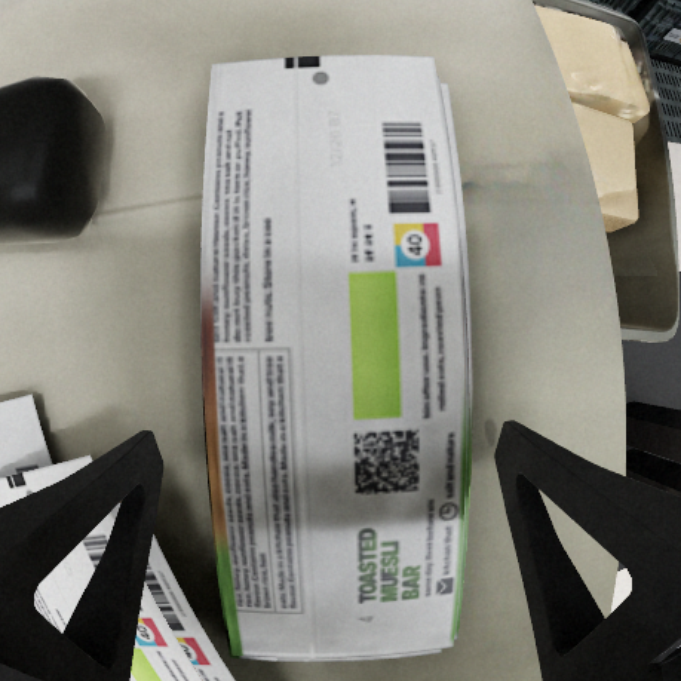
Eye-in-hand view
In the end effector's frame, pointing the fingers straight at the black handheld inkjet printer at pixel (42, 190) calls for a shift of 8 cm left and 6 cm up.
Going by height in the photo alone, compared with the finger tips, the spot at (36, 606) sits lower.
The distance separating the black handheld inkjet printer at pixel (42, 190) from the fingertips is 11 cm.
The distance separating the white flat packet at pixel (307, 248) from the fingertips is 6 cm.
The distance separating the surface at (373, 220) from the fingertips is 7 cm.
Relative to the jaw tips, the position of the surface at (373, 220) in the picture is higher.
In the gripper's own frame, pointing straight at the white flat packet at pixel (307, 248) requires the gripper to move up.
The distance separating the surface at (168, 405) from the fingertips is 7 cm.
